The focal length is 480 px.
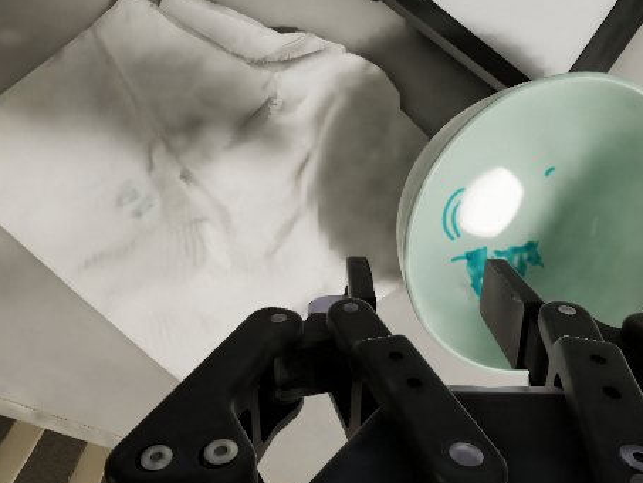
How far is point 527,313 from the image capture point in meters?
0.13

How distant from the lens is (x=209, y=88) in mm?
228

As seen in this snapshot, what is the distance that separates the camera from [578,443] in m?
0.08

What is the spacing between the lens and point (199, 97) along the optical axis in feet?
0.75

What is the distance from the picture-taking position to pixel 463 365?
0.33 metres

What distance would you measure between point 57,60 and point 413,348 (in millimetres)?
226

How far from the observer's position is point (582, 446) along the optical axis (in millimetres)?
77

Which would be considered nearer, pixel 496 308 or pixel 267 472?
pixel 496 308

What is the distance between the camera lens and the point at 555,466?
0.08 m

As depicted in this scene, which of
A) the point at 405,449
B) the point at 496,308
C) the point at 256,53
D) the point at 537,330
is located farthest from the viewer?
the point at 256,53

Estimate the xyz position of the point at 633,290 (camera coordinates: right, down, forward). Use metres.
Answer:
(0.168, 0.026, 0.254)

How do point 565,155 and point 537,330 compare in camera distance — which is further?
point 565,155

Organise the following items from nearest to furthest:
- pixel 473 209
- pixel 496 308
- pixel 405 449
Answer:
pixel 405 449
pixel 496 308
pixel 473 209

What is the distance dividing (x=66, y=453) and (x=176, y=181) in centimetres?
121.6

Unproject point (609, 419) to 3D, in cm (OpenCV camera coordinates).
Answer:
(4.7, 2.9, 7.8)

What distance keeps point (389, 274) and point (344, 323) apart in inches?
7.35

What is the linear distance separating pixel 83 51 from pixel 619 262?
302mm

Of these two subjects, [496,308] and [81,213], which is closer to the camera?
[496,308]

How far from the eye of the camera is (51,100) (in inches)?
9.31

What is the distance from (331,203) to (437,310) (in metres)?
0.08

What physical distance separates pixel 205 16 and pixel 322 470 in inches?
8.48

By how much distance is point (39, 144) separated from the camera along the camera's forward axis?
0.24 meters

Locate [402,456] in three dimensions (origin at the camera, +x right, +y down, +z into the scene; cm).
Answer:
(1.3, 3.6, 7.8)
